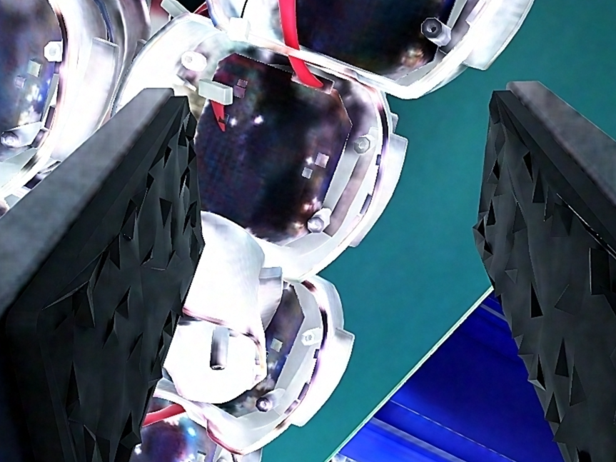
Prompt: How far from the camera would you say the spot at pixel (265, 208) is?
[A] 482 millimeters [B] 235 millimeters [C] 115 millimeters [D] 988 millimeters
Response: B

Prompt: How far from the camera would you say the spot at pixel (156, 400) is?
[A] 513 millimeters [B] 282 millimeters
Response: B

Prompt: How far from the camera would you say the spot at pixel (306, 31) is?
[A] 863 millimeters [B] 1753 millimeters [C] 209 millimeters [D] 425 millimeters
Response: C

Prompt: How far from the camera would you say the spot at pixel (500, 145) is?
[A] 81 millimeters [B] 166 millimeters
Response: A

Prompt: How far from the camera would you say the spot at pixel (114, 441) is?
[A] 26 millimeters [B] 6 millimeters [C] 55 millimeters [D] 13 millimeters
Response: C

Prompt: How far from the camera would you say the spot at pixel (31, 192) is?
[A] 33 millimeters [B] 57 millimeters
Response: B

